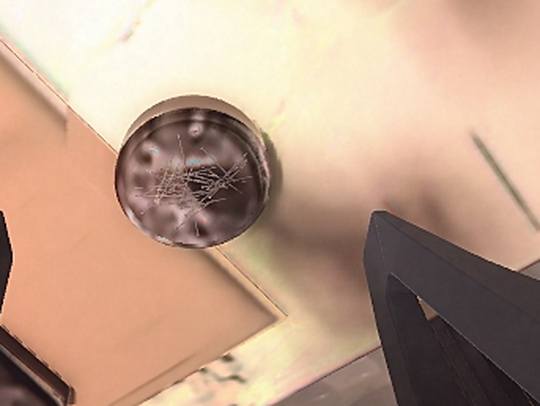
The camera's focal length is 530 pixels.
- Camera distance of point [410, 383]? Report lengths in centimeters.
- 10.5cm.
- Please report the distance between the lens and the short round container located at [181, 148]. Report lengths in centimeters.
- 26.4cm.
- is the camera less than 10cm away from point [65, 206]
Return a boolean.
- False
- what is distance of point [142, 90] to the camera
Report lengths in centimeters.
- 27.7cm.
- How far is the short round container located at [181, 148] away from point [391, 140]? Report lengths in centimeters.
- 12.0cm.
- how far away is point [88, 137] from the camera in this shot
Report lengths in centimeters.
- 28.4cm.
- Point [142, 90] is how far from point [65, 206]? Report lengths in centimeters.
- 8.7cm.
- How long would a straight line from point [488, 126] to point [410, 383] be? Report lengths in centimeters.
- 23.9cm.
